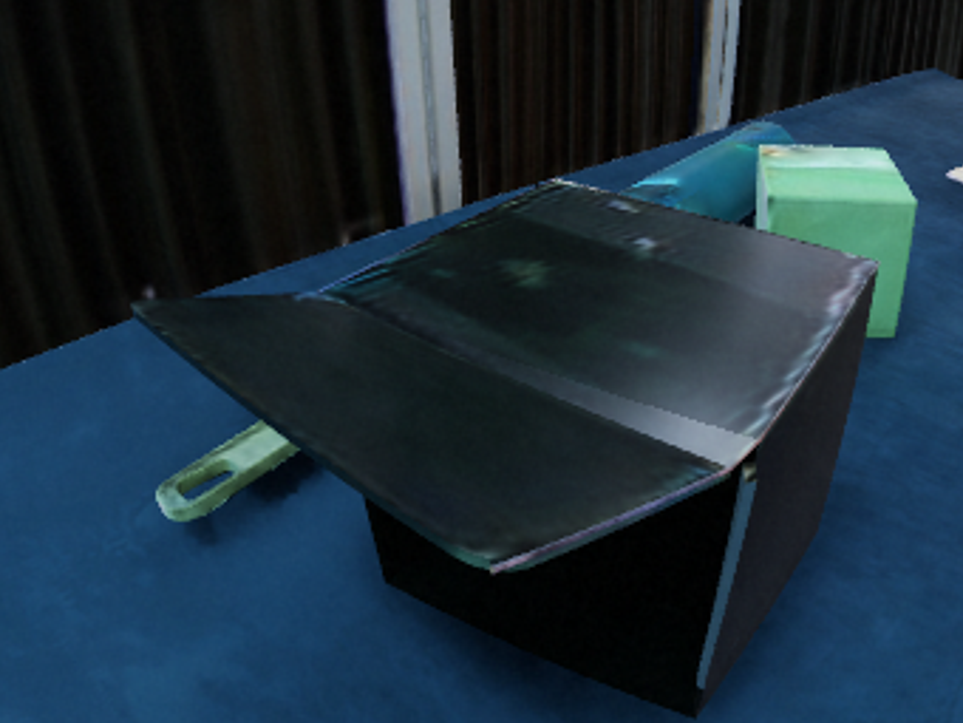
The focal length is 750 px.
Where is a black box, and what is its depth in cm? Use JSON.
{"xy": [647, 364], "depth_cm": 14.3}
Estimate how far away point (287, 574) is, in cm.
21.6
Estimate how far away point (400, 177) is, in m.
0.53
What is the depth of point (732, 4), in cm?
80.6
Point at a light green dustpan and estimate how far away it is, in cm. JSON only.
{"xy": [250, 455], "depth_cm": 23.5}
